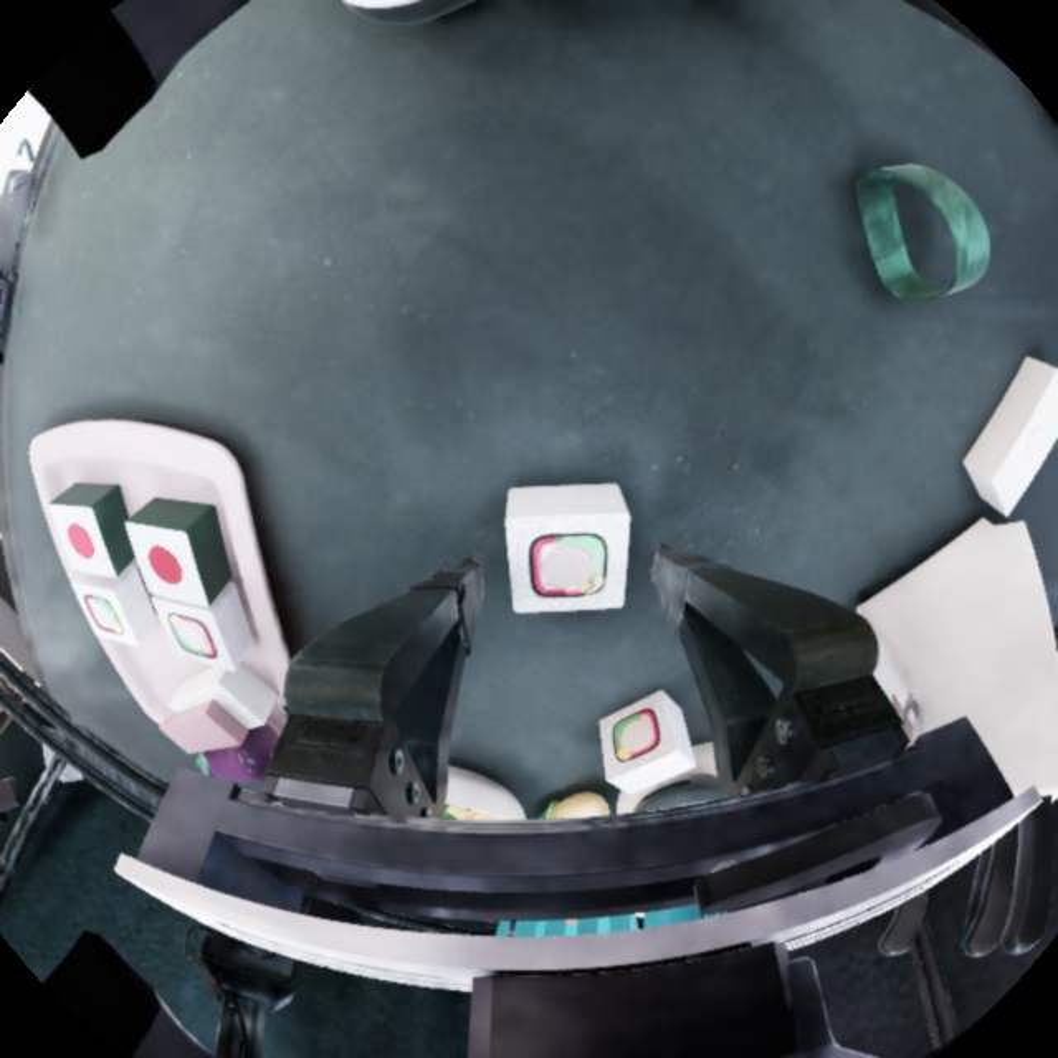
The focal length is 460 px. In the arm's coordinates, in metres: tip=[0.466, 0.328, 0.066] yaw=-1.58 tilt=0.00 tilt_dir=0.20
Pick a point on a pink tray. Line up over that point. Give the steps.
Pink tray: at (81, 457)
Going straight down, the gripper lands at: (564, 530)
Offset right in the image ≈ -0.202 m
Offset up in the image ≈ 0.054 m
Image right, in the arm's axes = (cos(yaw), sin(yaw)) = (cos(-1.58), sin(-1.58)) = (-0.009, -1.000)
Image up, in the arm's axes = (-sin(yaw), cos(yaw)) = (1.000, -0.009)
Move = offset right × image right + offset up × image up = -0.202 × (-0.009, -1.000) + 0.054 × (1.000, -0.009) = (0.056, 0.202) m
Target = tip + move = (0.466, 0.328) + (0.056, 0.202) = (0.522, 0.530) m
Length of the move = √(0.056² + 0.202²) = 0.210 m
Lined up already (within 0.02 m)? 0.210 ≥ 0.02, so no
